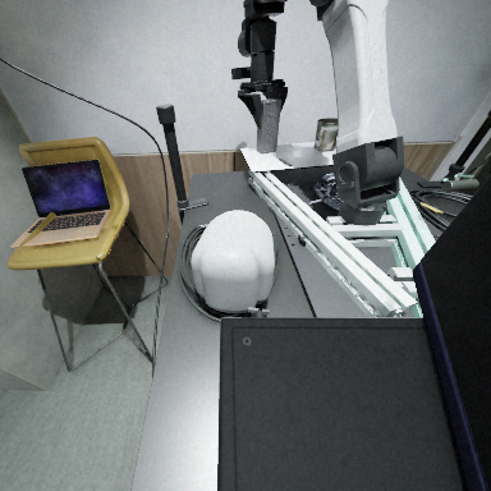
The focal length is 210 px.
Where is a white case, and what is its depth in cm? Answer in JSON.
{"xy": [239, 249], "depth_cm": 22.8}
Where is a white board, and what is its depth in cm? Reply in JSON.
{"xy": [256, 161], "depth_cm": 56.9}
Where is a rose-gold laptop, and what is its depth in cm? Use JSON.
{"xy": [79, 189], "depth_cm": 90.3}
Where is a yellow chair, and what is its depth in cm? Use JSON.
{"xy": [99, 148], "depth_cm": 86.2}
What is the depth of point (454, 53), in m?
0.717
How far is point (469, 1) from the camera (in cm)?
64.1
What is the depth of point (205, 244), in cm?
25.0
